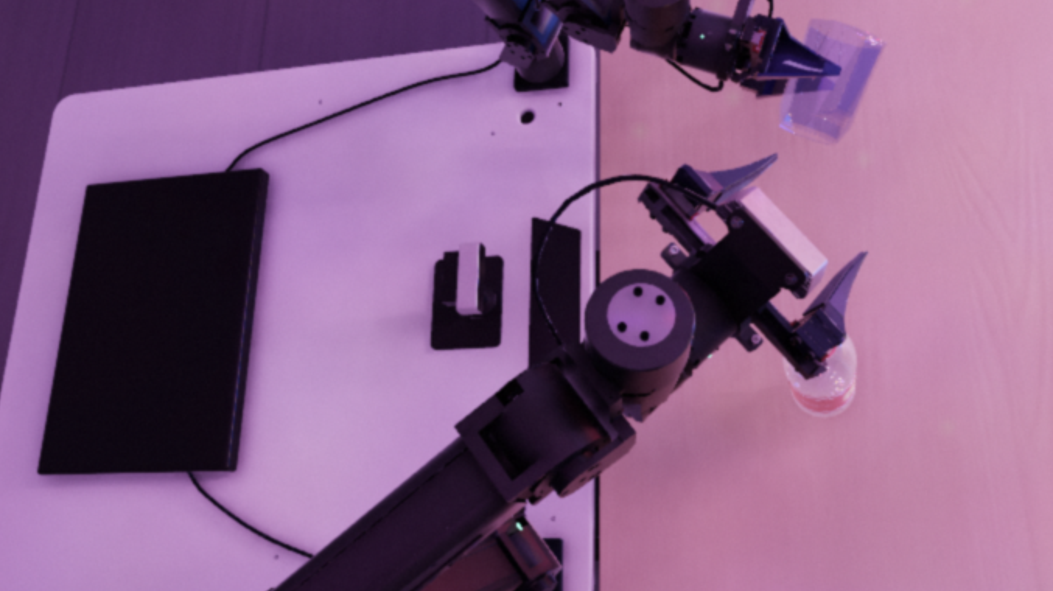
From one end to the other, the laptop is roughly 377 millimetres.
The scene depth at the laptop is 1152 millimetres.
